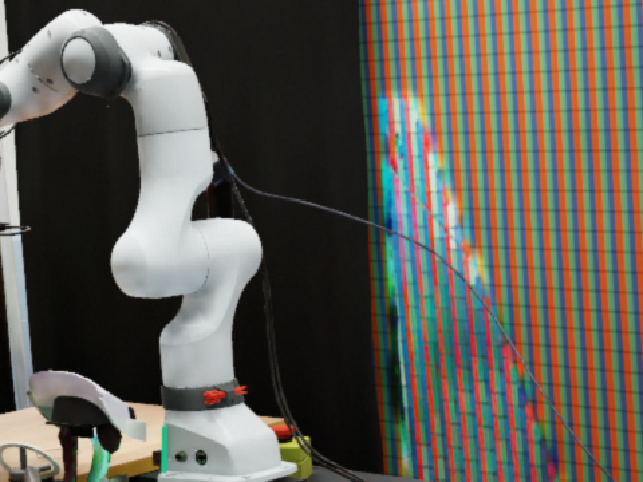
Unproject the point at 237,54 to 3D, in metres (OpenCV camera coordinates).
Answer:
(-0.162, -0.361, 3.761)

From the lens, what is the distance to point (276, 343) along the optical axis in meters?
3.801

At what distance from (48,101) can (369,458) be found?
1042 millimetres

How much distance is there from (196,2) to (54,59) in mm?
776

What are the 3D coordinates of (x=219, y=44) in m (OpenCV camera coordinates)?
(-0.198, -0.380, 3.774)

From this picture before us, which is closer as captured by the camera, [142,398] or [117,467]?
[117,467]

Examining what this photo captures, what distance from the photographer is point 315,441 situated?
377.9 cm

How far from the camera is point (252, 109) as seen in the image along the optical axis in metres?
3.763

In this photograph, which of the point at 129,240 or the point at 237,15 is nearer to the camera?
the point at 129,240

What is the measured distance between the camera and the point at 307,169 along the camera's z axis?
12.211ft

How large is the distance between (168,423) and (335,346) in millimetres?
821

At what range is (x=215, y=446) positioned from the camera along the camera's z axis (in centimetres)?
291.7

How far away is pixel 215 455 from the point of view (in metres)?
2.920

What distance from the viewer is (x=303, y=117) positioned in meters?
3.713

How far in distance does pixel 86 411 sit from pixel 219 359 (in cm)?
22.0

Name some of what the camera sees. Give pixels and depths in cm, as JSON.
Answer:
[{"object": "white curved shell", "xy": [59, 396], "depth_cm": 294.2}]

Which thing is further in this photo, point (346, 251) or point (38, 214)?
point (38, 214)

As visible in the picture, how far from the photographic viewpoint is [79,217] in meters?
4.032
